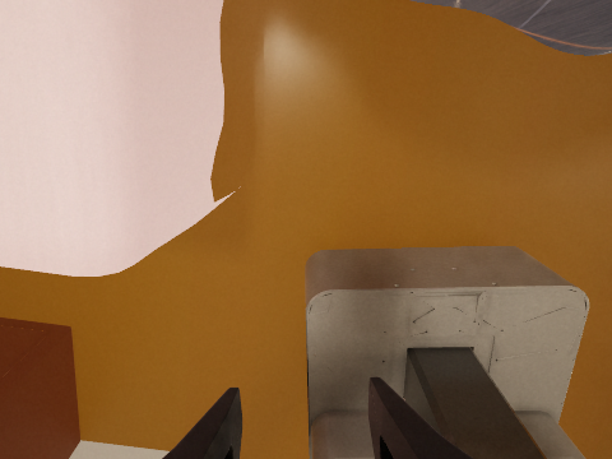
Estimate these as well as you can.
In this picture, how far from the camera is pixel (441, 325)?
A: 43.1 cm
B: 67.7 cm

B

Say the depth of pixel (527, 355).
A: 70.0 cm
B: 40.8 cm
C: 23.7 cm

A

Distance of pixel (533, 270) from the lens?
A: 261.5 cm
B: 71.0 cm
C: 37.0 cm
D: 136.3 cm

B

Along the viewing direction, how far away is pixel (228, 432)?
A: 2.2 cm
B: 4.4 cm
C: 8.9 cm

C

